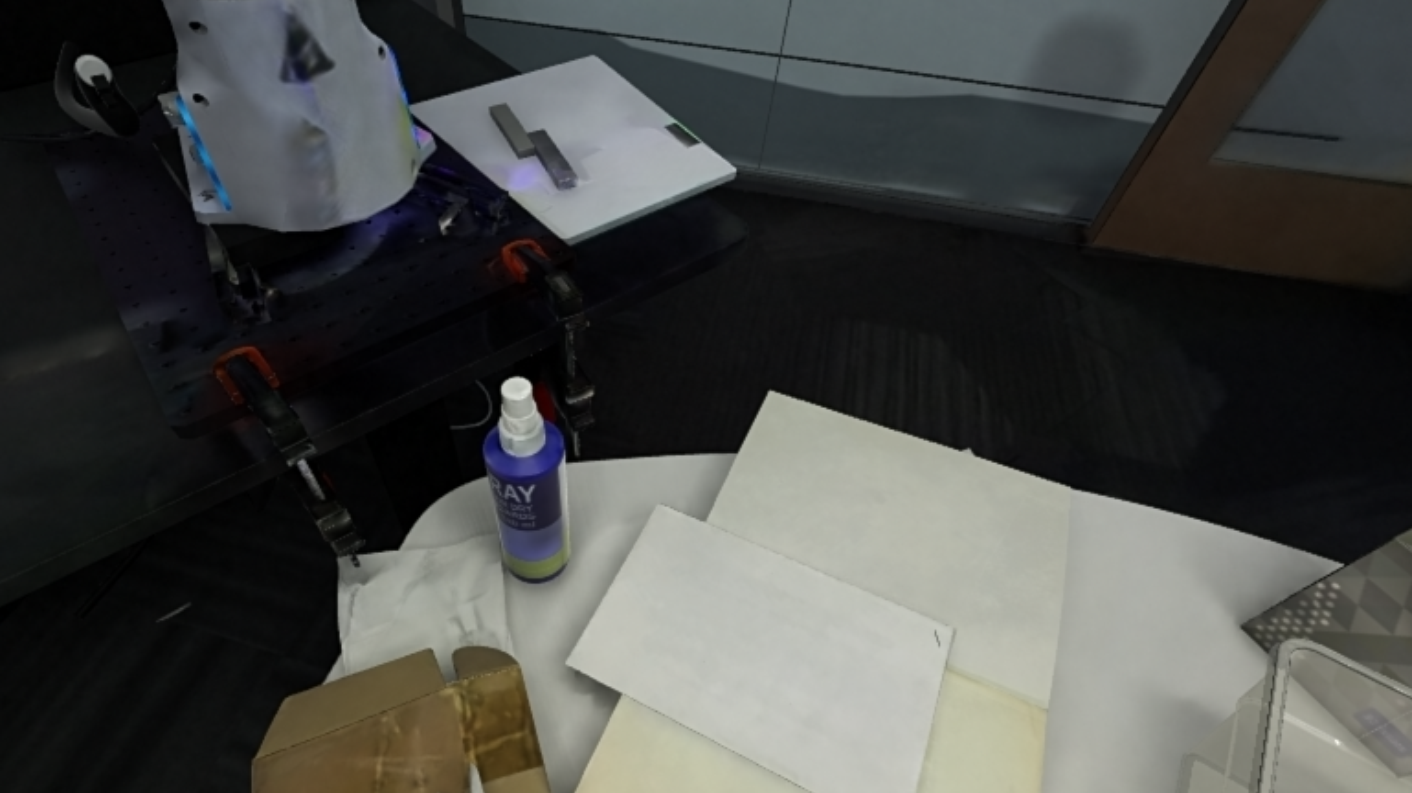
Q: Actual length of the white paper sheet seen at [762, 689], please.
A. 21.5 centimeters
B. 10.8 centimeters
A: A.
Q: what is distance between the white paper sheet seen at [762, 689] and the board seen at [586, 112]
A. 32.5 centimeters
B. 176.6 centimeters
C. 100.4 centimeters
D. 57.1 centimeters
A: D.
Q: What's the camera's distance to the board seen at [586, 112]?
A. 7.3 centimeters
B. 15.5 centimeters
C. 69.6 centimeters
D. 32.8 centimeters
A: C.
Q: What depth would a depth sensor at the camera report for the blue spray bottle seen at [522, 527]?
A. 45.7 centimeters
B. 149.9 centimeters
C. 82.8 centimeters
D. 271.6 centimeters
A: A.
